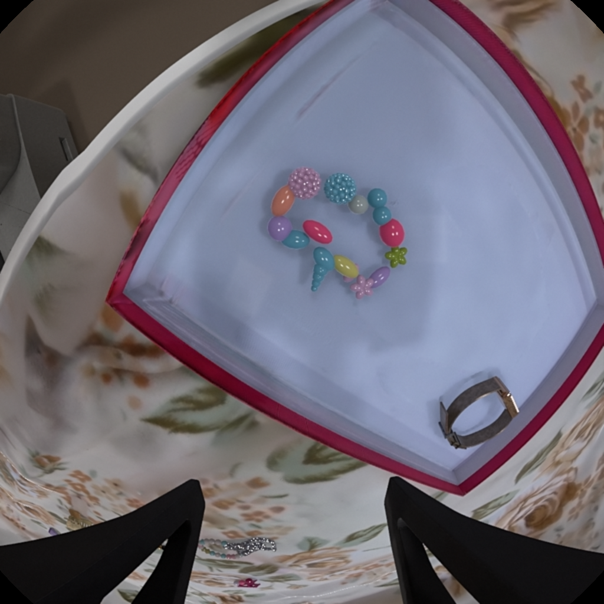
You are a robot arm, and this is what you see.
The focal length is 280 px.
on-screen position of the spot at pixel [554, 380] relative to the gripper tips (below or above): Above.
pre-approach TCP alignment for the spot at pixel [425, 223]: Right by 6.4 cm / up by 9.7 cm.
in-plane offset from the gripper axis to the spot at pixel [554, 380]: Right by 21.7 cm / down by 1.2 cm.
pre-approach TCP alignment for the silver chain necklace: Left by 5.1 cm / down by 21.0 cm.
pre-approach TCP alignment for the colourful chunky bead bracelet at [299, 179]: Right by 0.2 cm / up by 10.8 cm.
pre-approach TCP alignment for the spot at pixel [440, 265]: Right by 7.5 cm / up by 7.6 cm.
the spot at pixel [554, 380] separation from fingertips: 23.2 cm.
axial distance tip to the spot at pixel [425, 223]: 6.0 cm.
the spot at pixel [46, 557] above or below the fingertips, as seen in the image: Below.
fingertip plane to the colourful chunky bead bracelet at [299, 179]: 3.7 cm.
